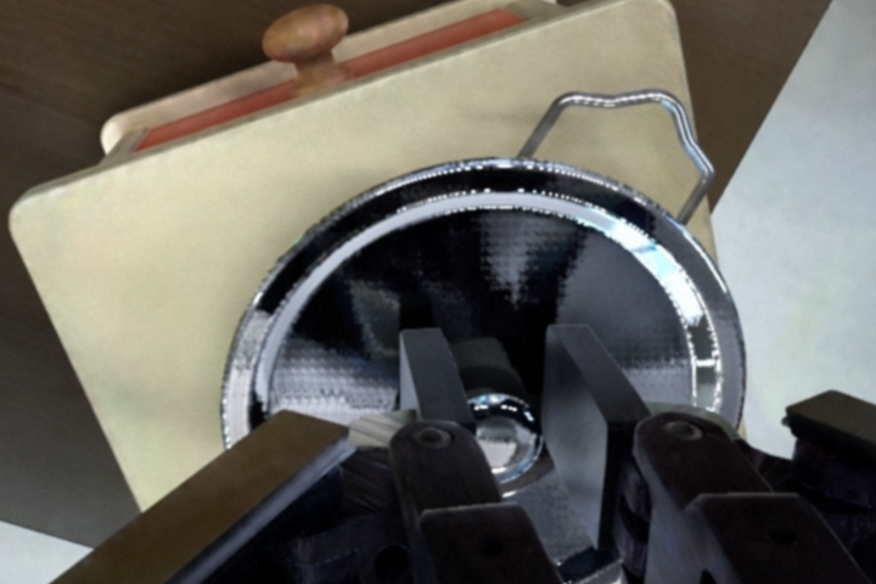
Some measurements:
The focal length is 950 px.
Tell the distance of the fingers tips to the silver pot near (x=652, y=95). About 6.0 cm
